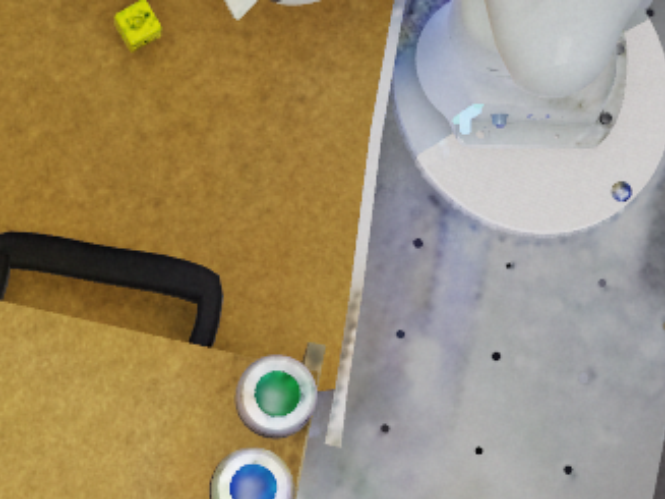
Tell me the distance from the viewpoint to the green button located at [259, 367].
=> 2.4 m
